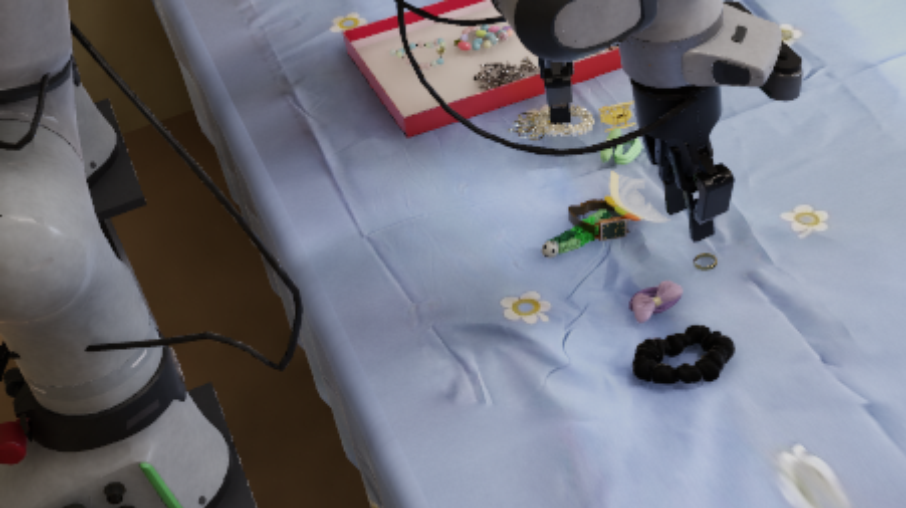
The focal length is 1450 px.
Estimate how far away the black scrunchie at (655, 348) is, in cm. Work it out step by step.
Actual size ≈ 9.1 cm
Edges: (633, 359), (734, 350)
Size in pixels = √((734 - 633)² + (359 - 350)²) = 101 px
Depth = focal length × actual size / size in pixels = 1450 × 9.1 / 101 = 130.6 cm
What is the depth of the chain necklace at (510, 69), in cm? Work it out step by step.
Actual size ≈ 7.2 cm
Edges: (474, 79), (534, 64)
Size in pixels = √((534 - 474)² + (79 - 64)²) = 62 px
Depth = focal length × actual size / size in pixels = 1450 × 7.2 / 62 = 168.4 cm
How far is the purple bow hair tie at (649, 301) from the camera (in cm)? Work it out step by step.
Actual size ≈ 5.1 cm
Edges: (633, 311), (680, 285)
Size in pixels = √((680 - 633)² + (311 - 285)²) = 54 px
Depth = focal length × actual size / size in pixels = 1450 × 5.1 / 54 = 136.9 cm
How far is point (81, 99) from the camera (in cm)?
163.7
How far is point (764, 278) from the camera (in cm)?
138.9
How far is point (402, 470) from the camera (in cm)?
125.3
